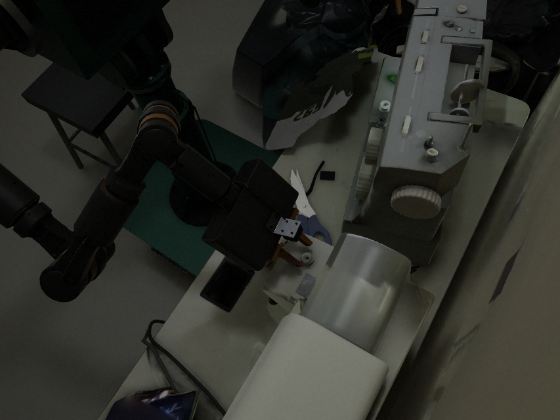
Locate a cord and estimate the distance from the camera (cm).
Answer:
[169, 356], 79.1 cm

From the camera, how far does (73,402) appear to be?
152.7 cm

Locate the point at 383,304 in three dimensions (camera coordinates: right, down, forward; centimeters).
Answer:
(12.3, 11.3, 55.0)

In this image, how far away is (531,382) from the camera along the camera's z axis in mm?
257

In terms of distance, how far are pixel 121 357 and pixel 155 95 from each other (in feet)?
3.184

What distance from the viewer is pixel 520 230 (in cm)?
52.5

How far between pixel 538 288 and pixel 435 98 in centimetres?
38.0

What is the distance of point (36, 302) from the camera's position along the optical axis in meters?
1.704

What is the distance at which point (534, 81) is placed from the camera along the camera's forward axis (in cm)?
193.5

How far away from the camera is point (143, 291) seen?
1682 mm

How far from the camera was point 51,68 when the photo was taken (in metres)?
1.602

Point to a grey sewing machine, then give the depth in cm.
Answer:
(432, 104), 64.6 cm

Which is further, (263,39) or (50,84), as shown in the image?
(50,84)

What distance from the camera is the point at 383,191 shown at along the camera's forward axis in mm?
670

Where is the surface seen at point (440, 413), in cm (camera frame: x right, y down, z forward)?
(15.9, 20.2, 46.0)

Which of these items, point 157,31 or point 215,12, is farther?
point 215,12

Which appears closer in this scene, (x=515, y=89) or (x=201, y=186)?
(x=201, y=186)

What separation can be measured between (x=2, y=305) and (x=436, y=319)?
5.136 feet

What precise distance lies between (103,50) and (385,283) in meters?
0.640
